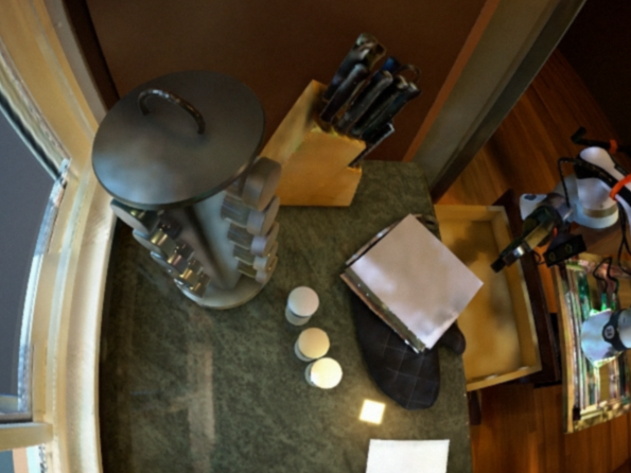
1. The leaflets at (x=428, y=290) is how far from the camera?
0.531 meters
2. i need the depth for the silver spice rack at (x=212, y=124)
0.256 meters
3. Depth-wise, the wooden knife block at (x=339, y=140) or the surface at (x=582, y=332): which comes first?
the wooden knife block at (x=339, y=140)
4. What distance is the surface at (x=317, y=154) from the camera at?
0.469 meters
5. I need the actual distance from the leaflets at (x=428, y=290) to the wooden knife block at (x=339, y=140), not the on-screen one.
0.290 meters
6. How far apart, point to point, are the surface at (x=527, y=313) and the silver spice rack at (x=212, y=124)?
0.796 meters
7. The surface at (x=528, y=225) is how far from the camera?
0.592 meters
